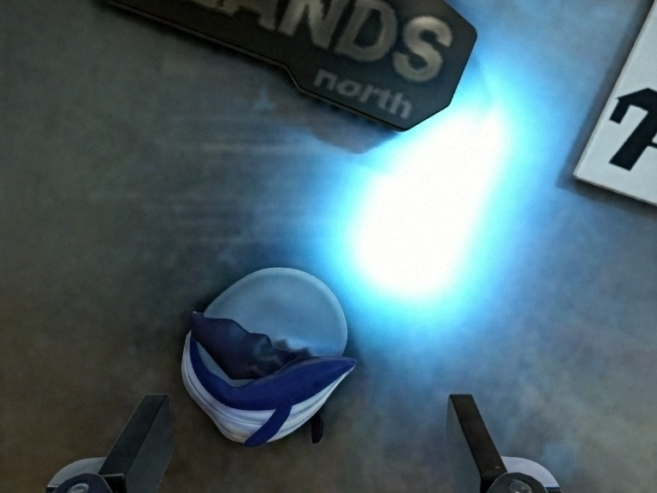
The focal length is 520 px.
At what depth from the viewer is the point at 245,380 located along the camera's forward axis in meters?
0.205

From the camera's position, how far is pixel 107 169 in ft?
0.667

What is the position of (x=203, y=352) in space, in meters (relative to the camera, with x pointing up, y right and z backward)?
(-0.041, -0.049, -0.203)

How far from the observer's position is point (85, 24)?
19.7cm

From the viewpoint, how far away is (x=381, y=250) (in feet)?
0.695

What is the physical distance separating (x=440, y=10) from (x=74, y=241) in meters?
0.165

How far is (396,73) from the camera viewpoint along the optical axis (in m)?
0.194

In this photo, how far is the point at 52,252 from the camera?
20.6cm

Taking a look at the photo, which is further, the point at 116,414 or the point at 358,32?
the point at 116,414

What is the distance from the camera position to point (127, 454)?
132mm

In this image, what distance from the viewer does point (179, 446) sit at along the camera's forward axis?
21.7 cm

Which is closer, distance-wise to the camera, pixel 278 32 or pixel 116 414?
pixel 278 32

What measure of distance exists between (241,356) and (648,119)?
185mm

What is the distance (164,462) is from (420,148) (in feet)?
0.472

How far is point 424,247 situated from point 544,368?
2.89 inches

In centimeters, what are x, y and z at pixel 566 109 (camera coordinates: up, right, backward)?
(5.5, 9.5, -20.9)

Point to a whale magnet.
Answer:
(282, 335)
